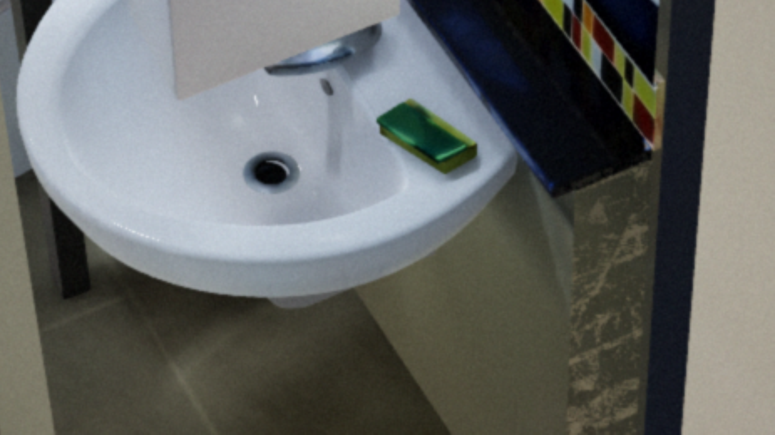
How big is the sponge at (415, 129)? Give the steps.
Physical size ≈ 10.8 cm
Edges: (388, 111), (465, 162)
Apparent size = √((465 - 388)² + (162 - 111)²) = 92 px
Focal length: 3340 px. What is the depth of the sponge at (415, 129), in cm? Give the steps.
Distance = focal length · physical size / apparent size = 3340 · 10.8 / 92 = 392.1 cm
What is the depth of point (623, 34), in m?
3.693
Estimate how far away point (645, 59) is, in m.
3.662
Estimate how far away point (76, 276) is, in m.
4.674
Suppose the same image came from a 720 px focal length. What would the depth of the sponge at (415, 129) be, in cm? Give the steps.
Distance = focal length · physical size / apparent size = 720 · 10.8 / 92 = 84.5 cm
